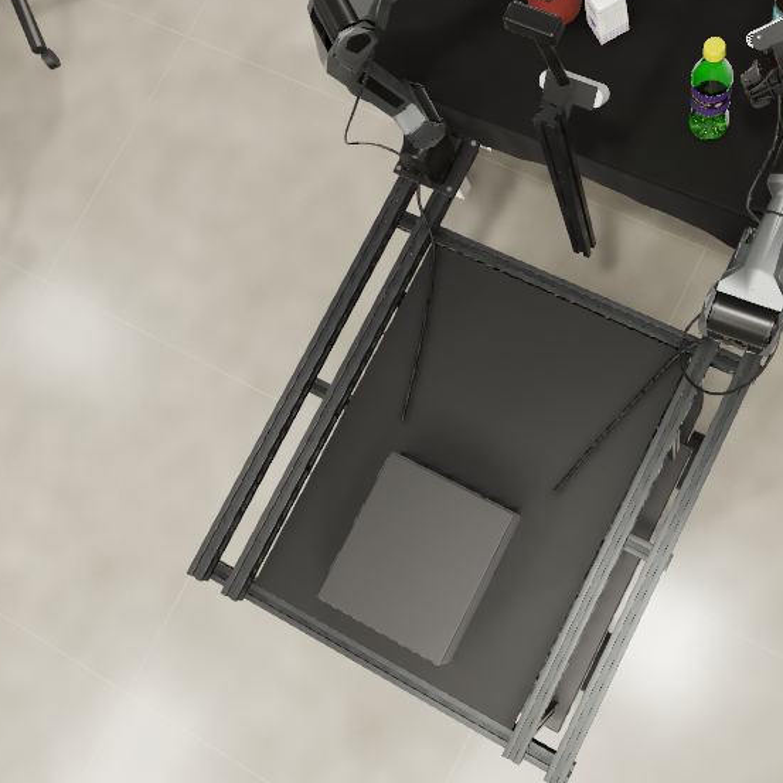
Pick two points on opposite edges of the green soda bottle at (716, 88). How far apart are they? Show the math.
Real span ~ 6.0 cm
Edge pixels: (691, 87), (731, 89)
Apparent span = sqrt((731 - 691)**2 + (89 - 87)**2) = 40 px
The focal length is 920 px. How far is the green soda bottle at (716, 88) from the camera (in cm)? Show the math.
Depth = focal length * real span / apparent span = 920 * 6.0 / 40 = 138.0 cm
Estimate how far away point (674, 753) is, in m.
2.039
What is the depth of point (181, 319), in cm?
245.5
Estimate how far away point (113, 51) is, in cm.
267.1
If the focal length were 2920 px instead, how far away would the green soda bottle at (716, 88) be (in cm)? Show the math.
Depth = focal length * real span / apparent span = 2920 * 6.0 / 40 = 438.0 cm
